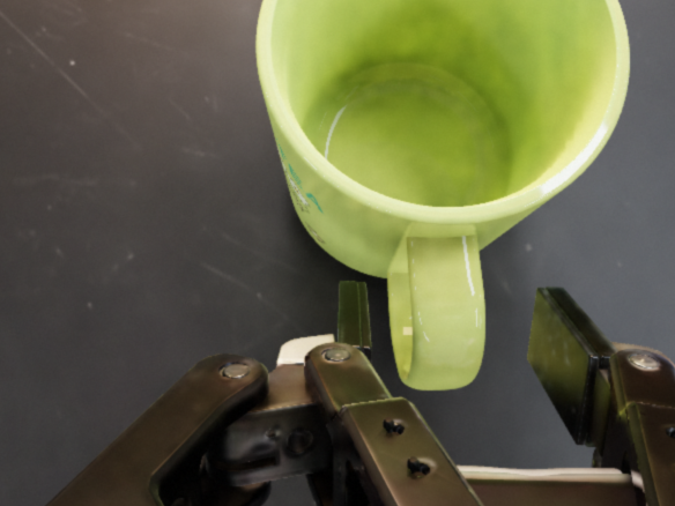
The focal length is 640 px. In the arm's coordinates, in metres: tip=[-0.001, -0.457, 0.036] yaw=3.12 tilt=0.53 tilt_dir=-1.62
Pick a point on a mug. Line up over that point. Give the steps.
Mug: at (507, 68)
Going straight down, the gripper lands at: (426, 326)
Gap right in the picture ≈ 0.024 m
Gap up in the picture ≈ 0.081 m
Picture right, in the arm's axes = (cos(yaw), sin(yaw)) = (cos(3.12), sin(3.12)) = (-1.000, 0.022)
Picture up, in the arm's axes = (-sin(yaw), cos(yaw)) = (-0.022, -1.000)
Move = gap right × picture right + gap up × picture up = 0.024 × (-1.000, 0.022) + 0.081 × (-0.022, -1.000) = (-0.026, -0.080) m
New position = tip + move = (-0.001, -0.457) + (-0.026, -0.080) = (-0.027, -0.537) m
Length of the move = √((-0.026)² + (-0.080)²) = 0.084 m
Already lined up (within 0.02 m)? 0.084 ≥ 0.02, so no
